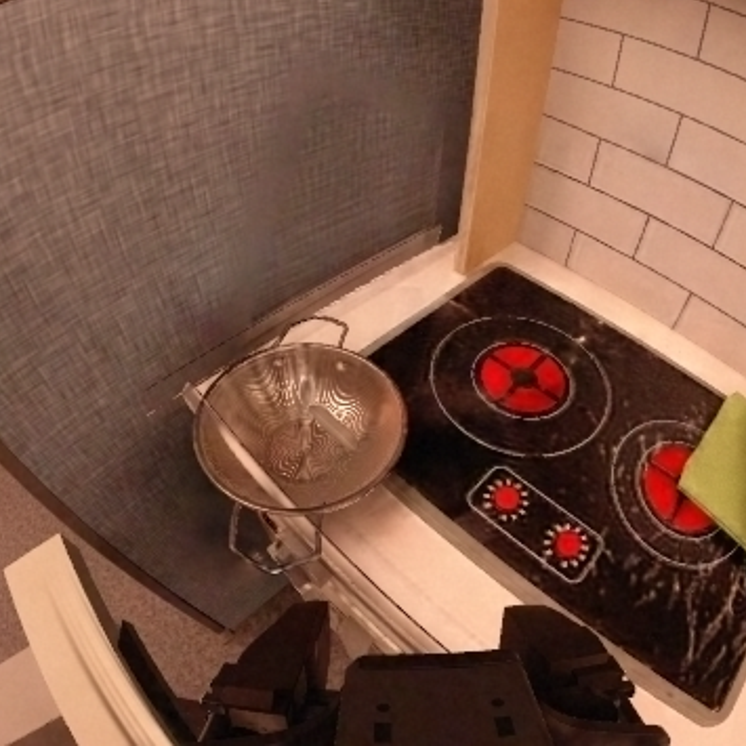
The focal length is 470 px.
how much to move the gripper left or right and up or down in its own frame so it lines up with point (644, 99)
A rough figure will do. Right: 15 cm; up: 24 cm.
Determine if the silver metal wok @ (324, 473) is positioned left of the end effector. Yes.
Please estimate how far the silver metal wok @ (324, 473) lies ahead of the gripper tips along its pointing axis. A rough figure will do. Roughly 9 cm.
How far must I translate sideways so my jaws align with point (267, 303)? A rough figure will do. Left: 11 cm.
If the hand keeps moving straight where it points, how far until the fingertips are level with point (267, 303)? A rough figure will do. Roughly 25 cm.
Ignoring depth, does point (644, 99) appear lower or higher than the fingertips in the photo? Higher.
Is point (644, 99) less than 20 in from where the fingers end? Yes.
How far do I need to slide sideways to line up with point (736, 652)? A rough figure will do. Right: 16 cm.
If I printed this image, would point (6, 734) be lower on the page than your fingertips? Yes.
